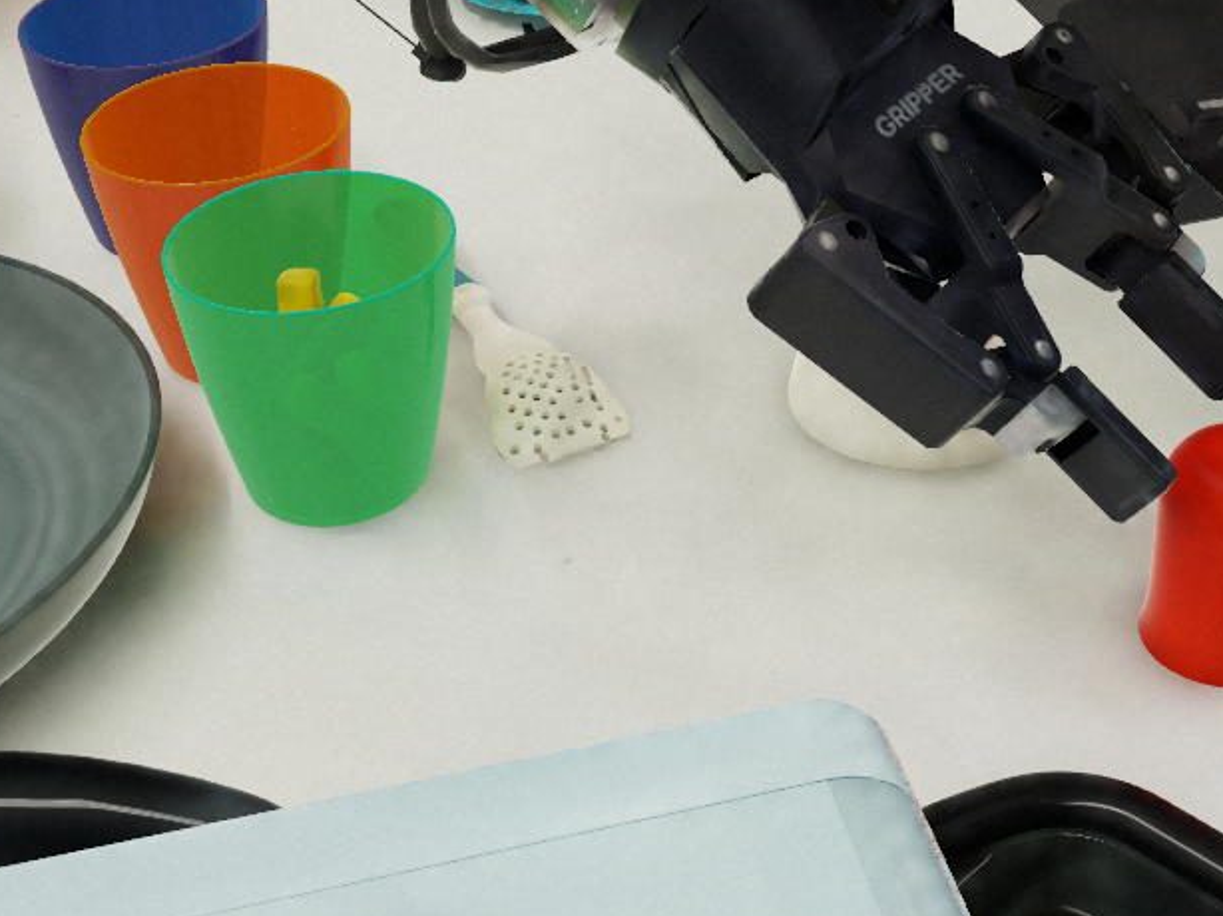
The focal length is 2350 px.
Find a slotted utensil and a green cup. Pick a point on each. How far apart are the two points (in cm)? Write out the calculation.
Slotted utensil: at (492, 345), depth ≈ 71.3 cm
Green cup: at (357, 429), depth ≈ 62.5 cm
Offset across the image ≈ 2.4 cm
Depth offset = 71.3 - 62.5 = 8.8 cm
Total distance = √(offset across the image² + depth offset²) = √(2.4² + 8.8²) = 9.1 cm
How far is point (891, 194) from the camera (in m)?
0.563
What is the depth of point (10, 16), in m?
0.945
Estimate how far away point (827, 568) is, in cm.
63.4
